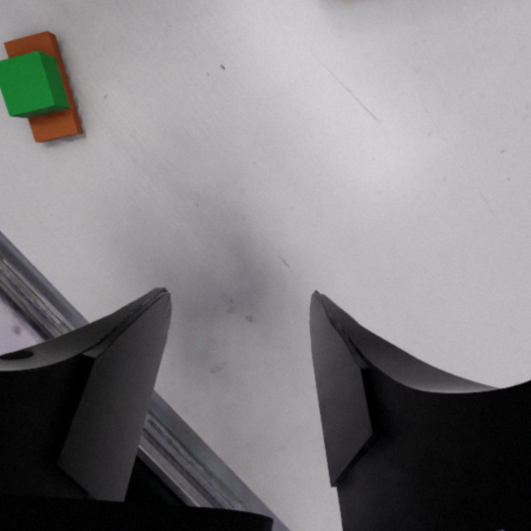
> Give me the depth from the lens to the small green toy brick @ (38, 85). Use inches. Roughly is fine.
9 in.
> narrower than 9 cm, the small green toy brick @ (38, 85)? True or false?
true
